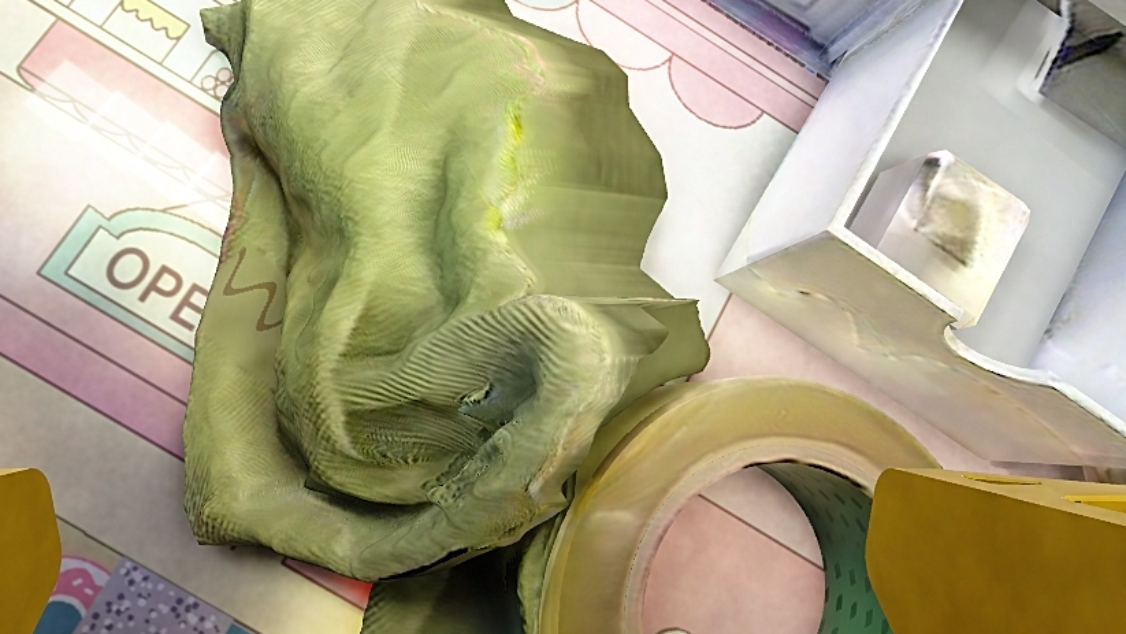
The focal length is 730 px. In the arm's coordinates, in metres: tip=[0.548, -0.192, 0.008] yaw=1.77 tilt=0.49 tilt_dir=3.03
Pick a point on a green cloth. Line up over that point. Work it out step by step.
Green cloth: pixel (349, 393)
Spot straight below the gripper: (411, 461)
Gap right in the picture ≈ -0.014 m
Gap up in the picture ≈ 0.016 m
Picture right, in the arm's axes = (cos(yaw), sin(yaw)) = (cos(1.77), sin(1.77)) = (-0.198, 0.980)
Picture up, in the arm's axes = (-sin(yaw), cos(yaw)) = (-0.980, -0.198)
Move = gap right × picture right + gap up × picture up = -0.014 × (-0.198, 0.980) + 0.016 × (-0.980, -0.198) = (-0.013, -0.017) m
New position = tip + move = (0.548, -0.192) + (-0.013, -0.017) = (0.535, -0.209) m
Length of the move = √((-0.013)² + (-0.017)²) = 0.021 m
Lined up to begin with (within 0.02 m)? 0.021 ≥ 0.02, so no
